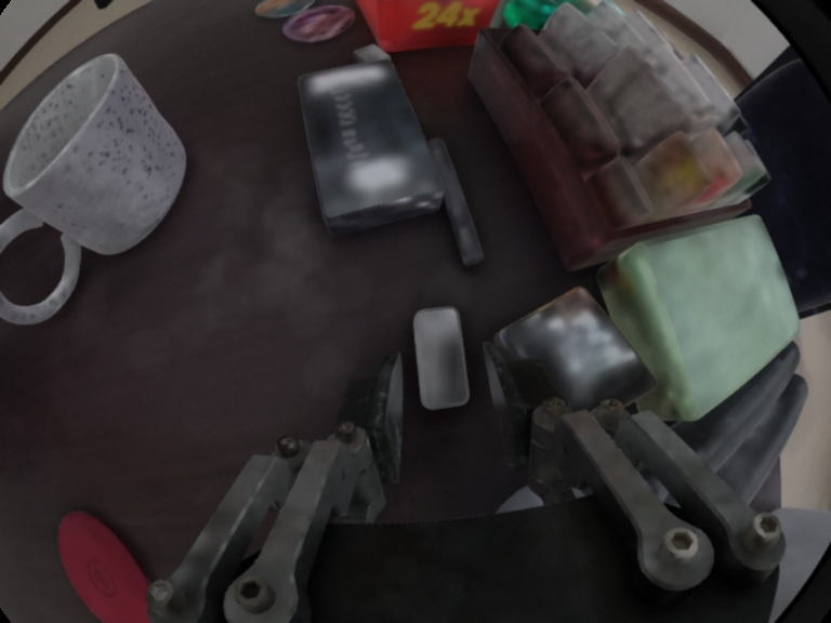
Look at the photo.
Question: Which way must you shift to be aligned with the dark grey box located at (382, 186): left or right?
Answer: left

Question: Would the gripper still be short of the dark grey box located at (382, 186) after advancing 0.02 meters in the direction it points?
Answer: yes

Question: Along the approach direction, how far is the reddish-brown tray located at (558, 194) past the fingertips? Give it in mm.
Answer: about 33 millimeters

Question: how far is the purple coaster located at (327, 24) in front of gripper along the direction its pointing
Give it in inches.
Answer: about 5.2 inches

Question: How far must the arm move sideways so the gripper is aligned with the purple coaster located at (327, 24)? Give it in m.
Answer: left by 0.082 meters

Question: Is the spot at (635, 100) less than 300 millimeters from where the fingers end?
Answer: yes

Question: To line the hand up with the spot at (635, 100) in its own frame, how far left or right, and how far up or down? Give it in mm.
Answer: right by 91 millimeters, up by 116 millimeters

